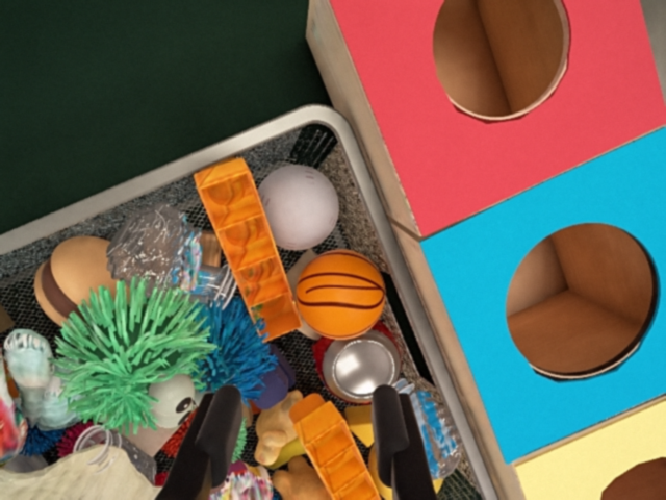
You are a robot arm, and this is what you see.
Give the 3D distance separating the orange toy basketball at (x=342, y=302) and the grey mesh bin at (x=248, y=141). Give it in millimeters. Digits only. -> 112
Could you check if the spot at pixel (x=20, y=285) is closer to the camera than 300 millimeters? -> Nope.
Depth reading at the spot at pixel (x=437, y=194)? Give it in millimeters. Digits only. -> 234
